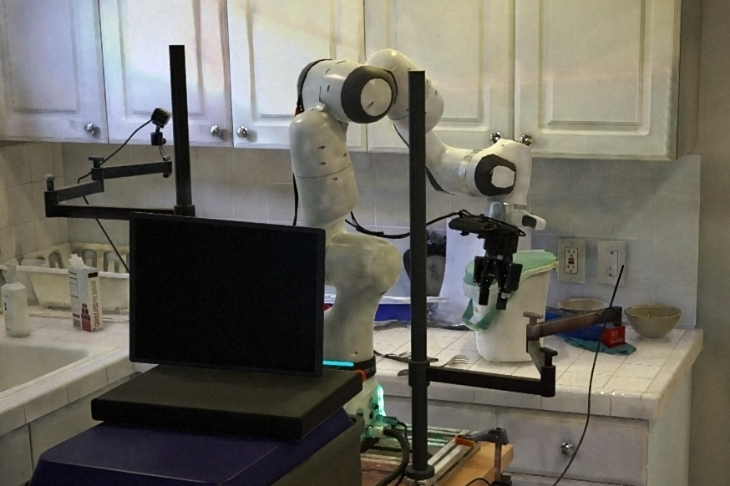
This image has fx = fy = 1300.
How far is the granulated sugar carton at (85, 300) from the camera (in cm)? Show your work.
Physical size ≈ 19.5 cm
Endpoints: (82, 259), (88, 331)
Apparent size = √((88 − 82)² + (331 − 259)²) = 72 px
Distance from the camera = focal length × physical size / apparent size = 1300 × 19.5 / 72 = 352.1 cm
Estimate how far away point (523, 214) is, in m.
2.720
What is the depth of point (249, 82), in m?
3.326
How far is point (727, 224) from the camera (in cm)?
330.2
